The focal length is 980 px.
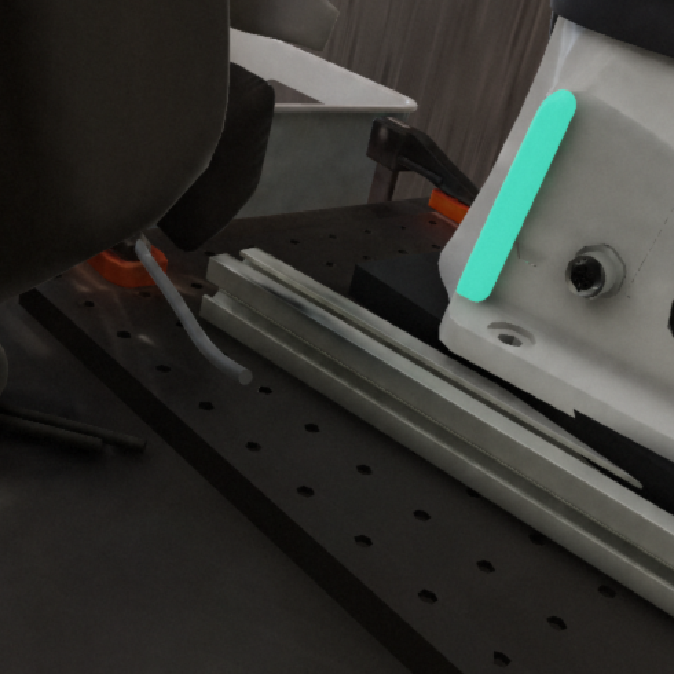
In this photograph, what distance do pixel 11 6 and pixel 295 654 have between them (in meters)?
0.167

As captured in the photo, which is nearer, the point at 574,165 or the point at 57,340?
the point at 574,165

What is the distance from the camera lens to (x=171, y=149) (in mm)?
171

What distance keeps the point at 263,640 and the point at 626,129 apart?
18.3cm

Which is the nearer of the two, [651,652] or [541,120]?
[651,652]

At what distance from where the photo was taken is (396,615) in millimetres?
252

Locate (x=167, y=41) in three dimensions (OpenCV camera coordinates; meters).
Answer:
(-0.029, -0.051, 0.168)

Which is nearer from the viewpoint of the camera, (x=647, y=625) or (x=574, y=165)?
(x=647, y=625)

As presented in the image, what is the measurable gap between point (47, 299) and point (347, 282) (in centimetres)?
13.6

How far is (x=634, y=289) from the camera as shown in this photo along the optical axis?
30.9cm

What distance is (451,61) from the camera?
1056 mm

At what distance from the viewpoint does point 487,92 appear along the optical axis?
1.023 m

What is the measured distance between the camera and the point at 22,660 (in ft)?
0.741

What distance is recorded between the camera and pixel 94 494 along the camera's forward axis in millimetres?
286

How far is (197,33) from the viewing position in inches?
6.85

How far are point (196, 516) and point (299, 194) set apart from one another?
49.6 centimetres

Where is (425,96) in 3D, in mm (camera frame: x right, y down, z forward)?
(98, -266, 1093)

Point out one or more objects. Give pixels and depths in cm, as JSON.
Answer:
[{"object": "clamp", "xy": [395, 139], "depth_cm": 57.2}, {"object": "silver aluminium profiles", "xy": [656, 568], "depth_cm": 28.1}]
